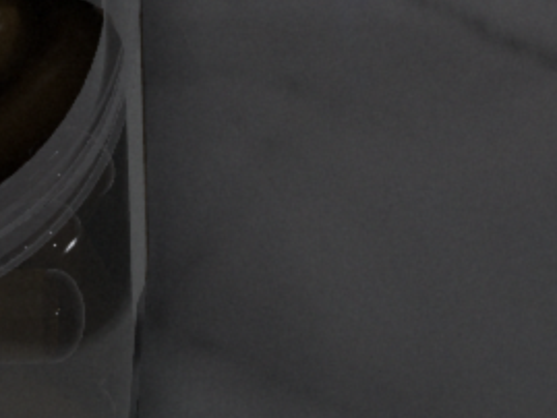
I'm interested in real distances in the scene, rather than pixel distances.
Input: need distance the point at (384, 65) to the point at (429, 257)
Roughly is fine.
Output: 3 centimetres
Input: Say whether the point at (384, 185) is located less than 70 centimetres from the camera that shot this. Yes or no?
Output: yes
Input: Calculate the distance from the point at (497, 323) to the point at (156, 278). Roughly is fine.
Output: 5 centimetres
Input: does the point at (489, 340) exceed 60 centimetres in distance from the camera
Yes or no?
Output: no
